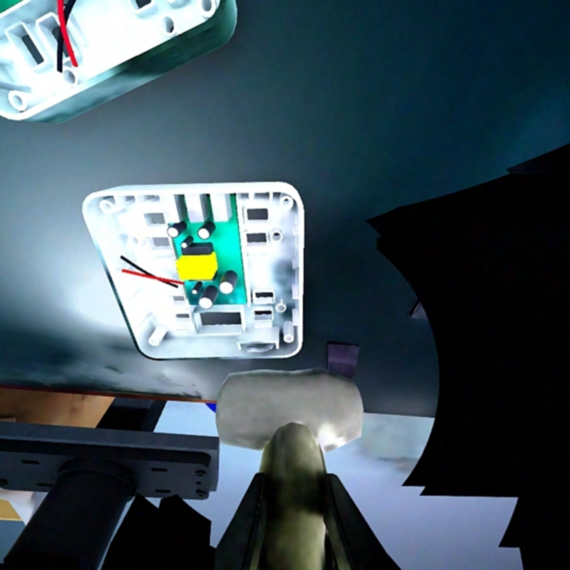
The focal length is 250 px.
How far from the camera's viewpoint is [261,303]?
15.4cm

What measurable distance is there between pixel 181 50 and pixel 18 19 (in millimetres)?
62

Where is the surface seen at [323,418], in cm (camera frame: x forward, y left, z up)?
(9.7, -1.5, -5.1)

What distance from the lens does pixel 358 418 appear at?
102 millimetres

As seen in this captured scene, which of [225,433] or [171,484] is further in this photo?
[171,484]

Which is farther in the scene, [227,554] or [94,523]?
[94,523]

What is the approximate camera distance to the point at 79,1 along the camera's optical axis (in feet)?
0.308

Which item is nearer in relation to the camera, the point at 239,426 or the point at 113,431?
the point at 239,426

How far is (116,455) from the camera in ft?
0.739

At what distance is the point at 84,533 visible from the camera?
0.618 ft

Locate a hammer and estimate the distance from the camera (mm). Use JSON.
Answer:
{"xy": [295, 510], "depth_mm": 81}

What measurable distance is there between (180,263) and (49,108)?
0.235 ft

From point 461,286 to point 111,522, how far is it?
311mm

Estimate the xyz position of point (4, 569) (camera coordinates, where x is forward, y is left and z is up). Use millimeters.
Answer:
(164, 181, -183)

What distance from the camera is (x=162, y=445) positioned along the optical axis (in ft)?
0.763

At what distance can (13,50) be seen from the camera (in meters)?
0.100

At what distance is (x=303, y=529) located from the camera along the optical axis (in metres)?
0.079

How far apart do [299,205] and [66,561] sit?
288 millimetres
